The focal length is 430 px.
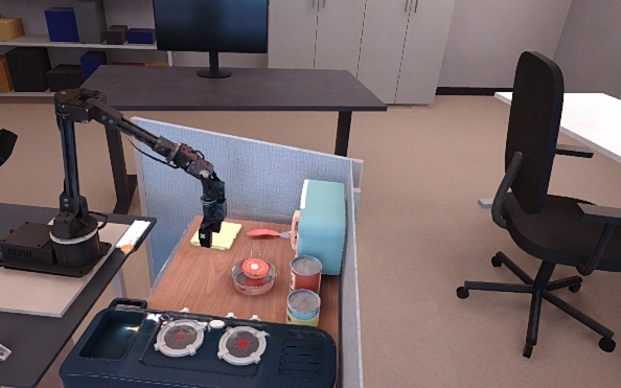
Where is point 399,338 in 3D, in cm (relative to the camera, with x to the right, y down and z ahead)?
(37.1, 59.9, 179.9)

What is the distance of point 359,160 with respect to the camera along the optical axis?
1.115 meters

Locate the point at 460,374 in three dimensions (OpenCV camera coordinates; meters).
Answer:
(0.574, 0.692, 1.662)

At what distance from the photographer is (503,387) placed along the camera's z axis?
1.628m

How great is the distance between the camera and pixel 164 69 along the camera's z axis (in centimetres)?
249.0

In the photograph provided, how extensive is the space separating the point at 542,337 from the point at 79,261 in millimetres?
1821

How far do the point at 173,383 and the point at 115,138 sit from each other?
6.313 feet

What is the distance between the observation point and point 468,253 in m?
2.361

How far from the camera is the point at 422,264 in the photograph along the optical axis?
2.250 metres

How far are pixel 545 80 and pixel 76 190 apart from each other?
1417mm

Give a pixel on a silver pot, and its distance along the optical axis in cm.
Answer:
(246, 281), 96.5 cm

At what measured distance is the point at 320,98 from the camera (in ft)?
7.196

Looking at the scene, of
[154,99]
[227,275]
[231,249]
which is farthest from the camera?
[154,99]

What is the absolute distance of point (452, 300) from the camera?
2023 mm

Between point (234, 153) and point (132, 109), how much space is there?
37.80 inches

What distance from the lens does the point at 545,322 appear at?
1.942 metres

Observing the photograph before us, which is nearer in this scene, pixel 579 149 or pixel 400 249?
pixel 579 149

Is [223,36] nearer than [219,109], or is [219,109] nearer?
[219,109]
